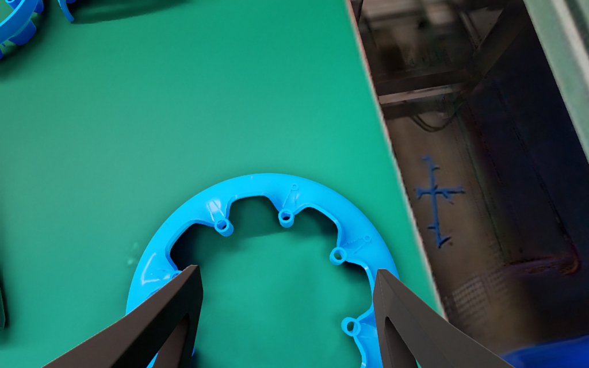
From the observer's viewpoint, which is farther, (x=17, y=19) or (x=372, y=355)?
(x=17, y=19)

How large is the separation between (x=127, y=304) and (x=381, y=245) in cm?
13.6

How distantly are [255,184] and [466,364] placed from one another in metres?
0.138

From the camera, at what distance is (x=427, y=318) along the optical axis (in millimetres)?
77

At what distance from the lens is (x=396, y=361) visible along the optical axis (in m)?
0.093

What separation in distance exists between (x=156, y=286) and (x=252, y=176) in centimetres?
7.6

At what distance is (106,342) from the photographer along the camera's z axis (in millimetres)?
65

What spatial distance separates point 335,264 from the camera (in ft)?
0.573

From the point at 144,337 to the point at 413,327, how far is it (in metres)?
0.061

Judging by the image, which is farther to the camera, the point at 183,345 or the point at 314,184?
the point at 314,184

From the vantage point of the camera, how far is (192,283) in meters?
0.100

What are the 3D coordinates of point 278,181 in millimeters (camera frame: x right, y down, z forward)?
(-9, -1, 187)

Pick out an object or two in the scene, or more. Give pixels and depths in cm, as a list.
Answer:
- blue plastic ring (287, 194): 18.2 cm

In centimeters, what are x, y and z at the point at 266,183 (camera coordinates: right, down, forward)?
(-1.6, 0.0, 18.5)

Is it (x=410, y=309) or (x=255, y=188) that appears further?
(x=255, y=188)

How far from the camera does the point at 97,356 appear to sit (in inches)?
2.40

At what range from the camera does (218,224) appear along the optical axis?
6.93 inches

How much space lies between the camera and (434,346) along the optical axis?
0.068 metres
